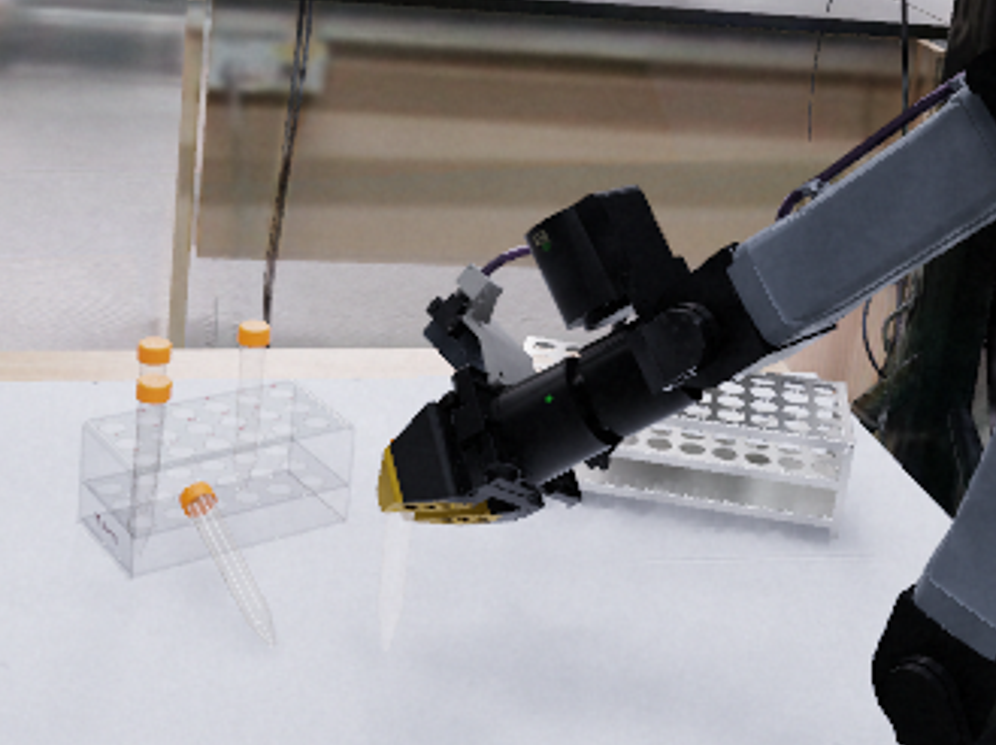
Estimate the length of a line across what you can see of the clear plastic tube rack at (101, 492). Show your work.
True span ≈ 17.5 cm
Edge pixels: (79, 505), (353, 450)
Apparent span = sqrt((353 - 79)^2 + (505 - 450)^2) = 279 px
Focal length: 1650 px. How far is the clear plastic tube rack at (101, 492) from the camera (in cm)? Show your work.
Distance = focal length * true span / apparent span = 1650 * 17.5 / 279 = 103.5 cm
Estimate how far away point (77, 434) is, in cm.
117.1
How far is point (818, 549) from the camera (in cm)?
114.0
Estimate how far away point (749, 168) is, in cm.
267.2
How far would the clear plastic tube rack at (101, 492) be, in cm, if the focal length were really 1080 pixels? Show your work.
Distance = focal length * true span / apparent span = 1080 * 17.5 / 279 = 67.7 cm
